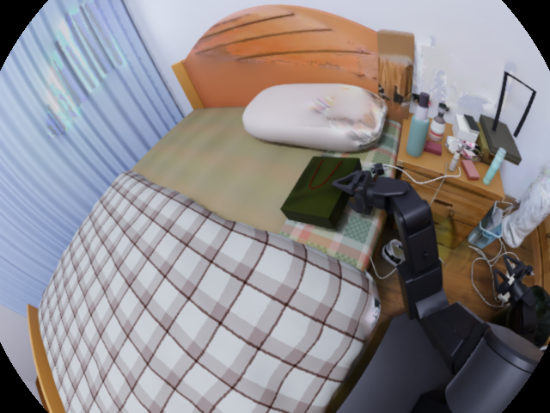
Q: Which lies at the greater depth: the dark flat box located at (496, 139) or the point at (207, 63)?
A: The point at (207, 63)
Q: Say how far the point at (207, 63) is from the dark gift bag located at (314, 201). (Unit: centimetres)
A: 118.8cm
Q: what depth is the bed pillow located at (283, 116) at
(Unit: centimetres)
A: 76.9cm
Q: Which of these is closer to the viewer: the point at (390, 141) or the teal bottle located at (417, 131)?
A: The teal bottle located at (417, 131)
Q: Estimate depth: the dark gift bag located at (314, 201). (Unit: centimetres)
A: 53.1cm
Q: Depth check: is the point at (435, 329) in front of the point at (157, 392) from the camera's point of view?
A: Yes
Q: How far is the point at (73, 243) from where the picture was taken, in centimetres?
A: 74.7cm
